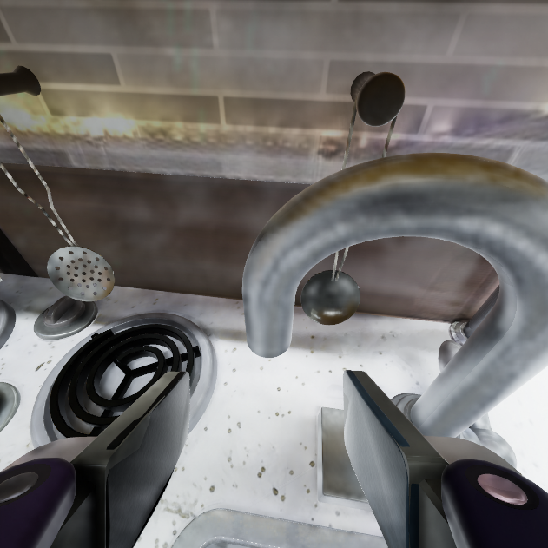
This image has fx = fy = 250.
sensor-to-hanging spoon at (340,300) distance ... 0.18 metres
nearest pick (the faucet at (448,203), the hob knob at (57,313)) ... The faucet
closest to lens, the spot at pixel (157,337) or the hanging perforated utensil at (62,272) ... The hanging perforated utensil at (62,272)
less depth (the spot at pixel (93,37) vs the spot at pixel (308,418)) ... The spot at pixel (93,37)
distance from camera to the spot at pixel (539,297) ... 0.06 metres
